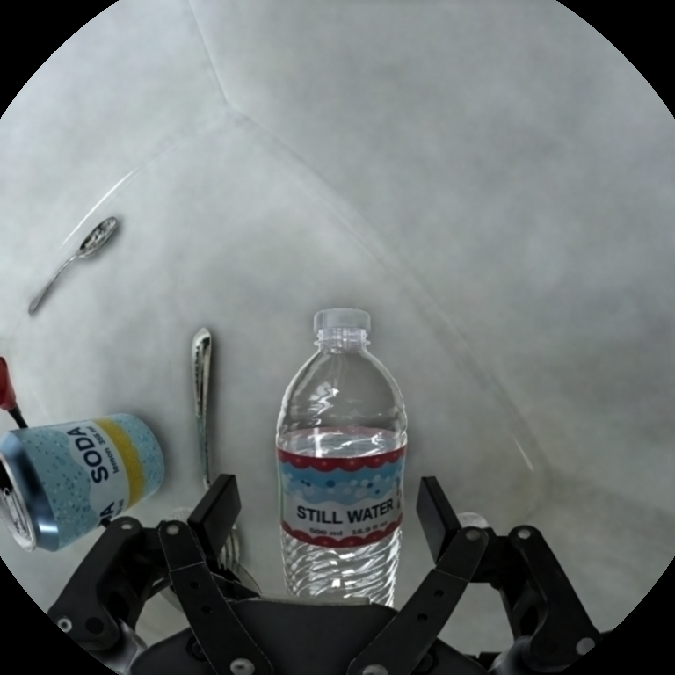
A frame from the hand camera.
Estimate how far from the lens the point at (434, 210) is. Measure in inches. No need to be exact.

4 inches from the camera.

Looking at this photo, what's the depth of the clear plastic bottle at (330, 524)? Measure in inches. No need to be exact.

4 inches or so.

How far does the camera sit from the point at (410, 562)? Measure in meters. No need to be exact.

It's roughly 0.15 meters from the lens.

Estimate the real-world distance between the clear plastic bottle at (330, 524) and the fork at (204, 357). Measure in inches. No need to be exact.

They're about 5 inches apart.

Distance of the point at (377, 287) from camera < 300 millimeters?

yes

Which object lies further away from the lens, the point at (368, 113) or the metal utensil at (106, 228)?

The metal utensil at (106, 228).

